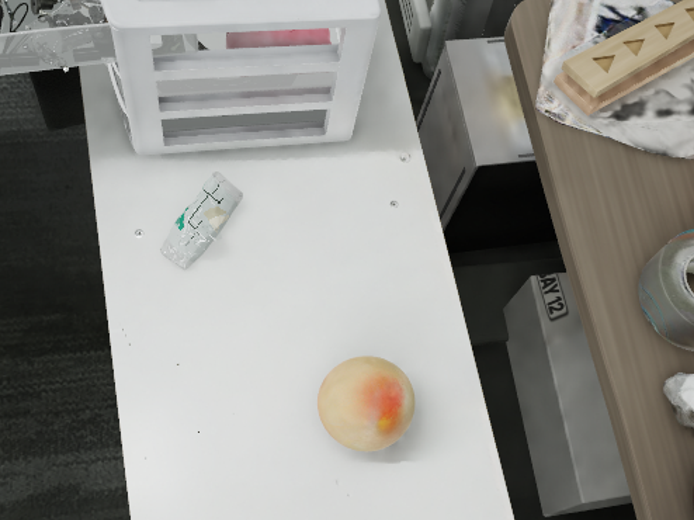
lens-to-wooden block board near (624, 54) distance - 93.3 cm.
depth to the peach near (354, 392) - 64.2 cm.
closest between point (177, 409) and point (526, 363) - Point (177, 409).
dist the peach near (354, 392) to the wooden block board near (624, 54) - 51.9 cm.
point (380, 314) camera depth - 74.6 cm.
